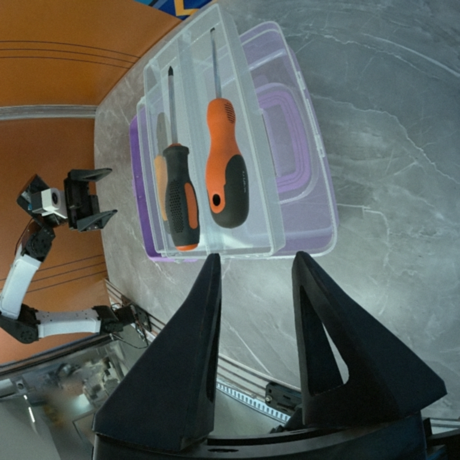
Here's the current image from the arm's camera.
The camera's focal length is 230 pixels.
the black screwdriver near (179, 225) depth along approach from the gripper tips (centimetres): 8.0
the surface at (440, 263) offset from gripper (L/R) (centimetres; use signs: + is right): 20.6
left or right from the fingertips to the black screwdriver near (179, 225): left
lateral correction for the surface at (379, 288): right
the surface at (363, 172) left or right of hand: right
